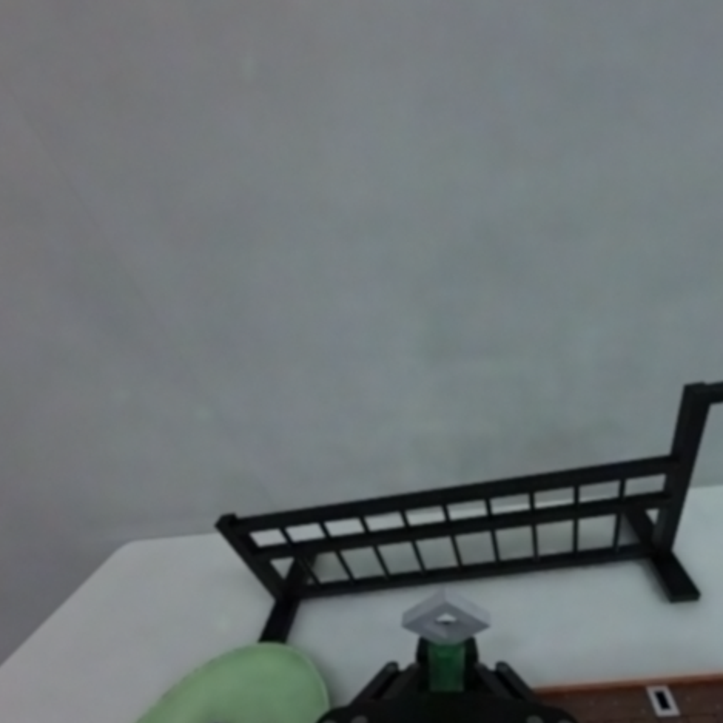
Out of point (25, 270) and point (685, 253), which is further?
point (25, 270)

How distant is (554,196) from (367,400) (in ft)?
0.857

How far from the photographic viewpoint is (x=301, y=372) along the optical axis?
0.412m

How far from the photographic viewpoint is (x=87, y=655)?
42.6 centimetres

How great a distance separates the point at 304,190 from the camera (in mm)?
343

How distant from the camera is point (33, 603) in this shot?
81.4 cm

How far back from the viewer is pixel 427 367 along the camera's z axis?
1.196ft

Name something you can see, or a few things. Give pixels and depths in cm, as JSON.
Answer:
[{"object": "railing", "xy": [665, 571], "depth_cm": 23.1}]

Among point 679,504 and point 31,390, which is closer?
point 679,504

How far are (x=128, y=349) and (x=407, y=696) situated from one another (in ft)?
1.489

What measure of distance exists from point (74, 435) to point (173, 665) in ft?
1.054

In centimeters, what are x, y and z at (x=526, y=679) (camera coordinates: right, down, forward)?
(13.9, 27.4, 21.4)

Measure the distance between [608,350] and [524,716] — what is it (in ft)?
1.043

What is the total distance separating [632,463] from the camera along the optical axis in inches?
8.93

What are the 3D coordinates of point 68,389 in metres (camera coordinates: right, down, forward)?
(-0.323, 0.056, 0.514)

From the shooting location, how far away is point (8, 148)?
1.345 ft

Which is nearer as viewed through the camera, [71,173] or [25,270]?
[71,173]

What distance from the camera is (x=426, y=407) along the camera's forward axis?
0.382 meters
